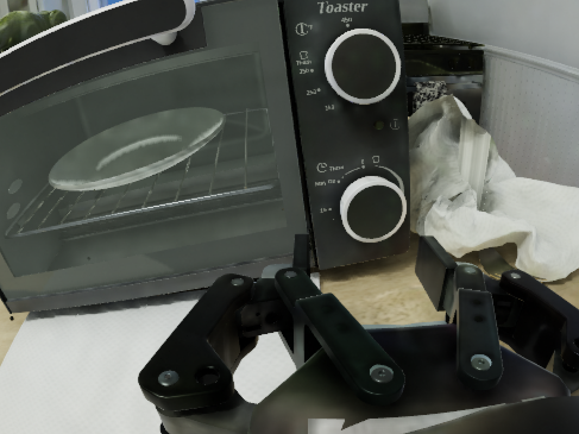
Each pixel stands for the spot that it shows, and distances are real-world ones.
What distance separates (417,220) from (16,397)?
0.360 m

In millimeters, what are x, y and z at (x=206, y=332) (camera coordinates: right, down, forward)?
(-23, 32, 88)

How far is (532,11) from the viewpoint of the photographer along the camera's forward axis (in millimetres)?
1016

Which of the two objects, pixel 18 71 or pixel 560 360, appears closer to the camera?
pixel 560 360

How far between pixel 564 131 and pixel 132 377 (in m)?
1.592

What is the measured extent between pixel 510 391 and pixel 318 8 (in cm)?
19.6

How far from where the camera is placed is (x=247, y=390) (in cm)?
18.2

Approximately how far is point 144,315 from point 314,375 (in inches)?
8.17

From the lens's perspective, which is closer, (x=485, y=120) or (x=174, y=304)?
(x=174, y=304)

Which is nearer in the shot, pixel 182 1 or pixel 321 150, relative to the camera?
pixel 182 1

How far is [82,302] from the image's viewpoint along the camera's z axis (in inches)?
9.24

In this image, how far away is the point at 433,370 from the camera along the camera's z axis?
0.240 feet

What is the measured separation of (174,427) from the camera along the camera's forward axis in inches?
2.75

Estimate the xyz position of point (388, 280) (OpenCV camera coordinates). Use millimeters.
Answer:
(76, 49, 250)

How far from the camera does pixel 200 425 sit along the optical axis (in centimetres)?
6.8

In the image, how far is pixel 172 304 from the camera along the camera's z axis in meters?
0.249

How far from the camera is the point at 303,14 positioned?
0.550ft

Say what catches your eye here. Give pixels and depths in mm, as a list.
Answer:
- black toaster oven (268, 133): 197 mm
